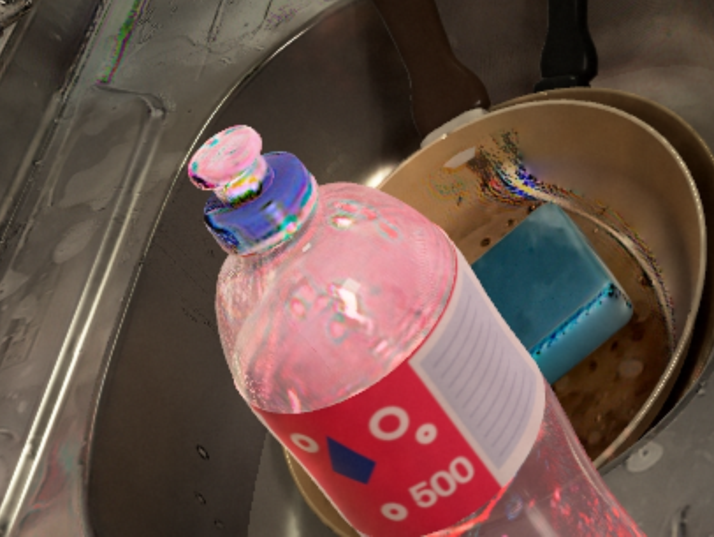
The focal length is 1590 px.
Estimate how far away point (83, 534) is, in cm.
65.1
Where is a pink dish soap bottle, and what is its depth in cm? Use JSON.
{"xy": [394, 451], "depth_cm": 35.9}
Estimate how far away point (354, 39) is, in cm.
90.0
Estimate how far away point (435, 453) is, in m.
0.36
